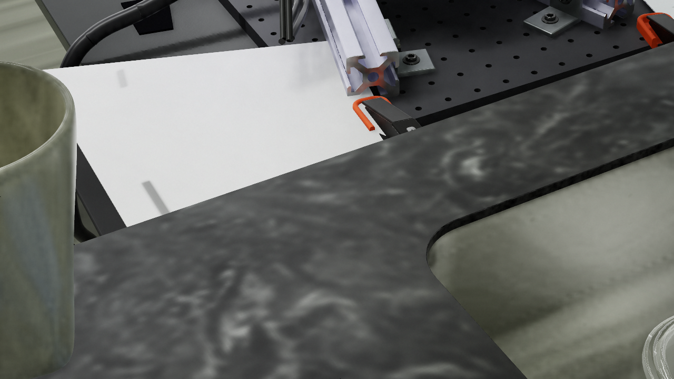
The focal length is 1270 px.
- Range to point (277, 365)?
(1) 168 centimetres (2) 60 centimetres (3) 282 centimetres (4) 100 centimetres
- 2
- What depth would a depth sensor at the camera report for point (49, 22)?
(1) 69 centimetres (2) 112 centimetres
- 2
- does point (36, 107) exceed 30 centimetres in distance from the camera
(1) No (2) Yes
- 2
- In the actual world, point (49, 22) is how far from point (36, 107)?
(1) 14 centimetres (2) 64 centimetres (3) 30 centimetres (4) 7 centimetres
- 2
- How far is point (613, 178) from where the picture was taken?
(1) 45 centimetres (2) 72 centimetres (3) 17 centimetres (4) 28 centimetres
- 2
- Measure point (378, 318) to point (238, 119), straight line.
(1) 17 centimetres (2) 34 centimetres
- 2
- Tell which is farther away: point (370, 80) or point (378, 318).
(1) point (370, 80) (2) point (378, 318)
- 1
